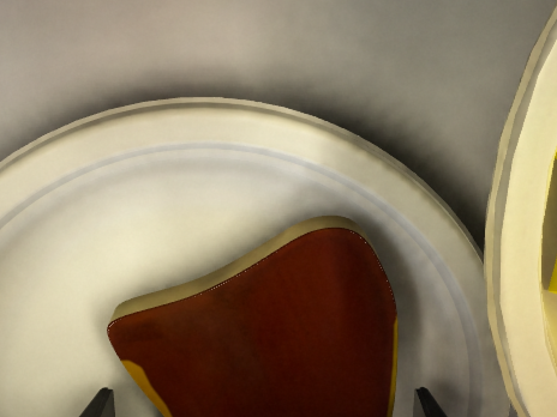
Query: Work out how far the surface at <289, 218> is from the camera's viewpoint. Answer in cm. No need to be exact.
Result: About 17 centimetres.
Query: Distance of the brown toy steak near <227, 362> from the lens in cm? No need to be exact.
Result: About 16 centimetres.
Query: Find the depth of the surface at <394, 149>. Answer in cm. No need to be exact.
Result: About 17 centimetres.
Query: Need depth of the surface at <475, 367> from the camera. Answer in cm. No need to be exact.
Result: About 17 centimetres.
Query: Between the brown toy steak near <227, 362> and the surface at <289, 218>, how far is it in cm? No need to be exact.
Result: About 4 centimetres.
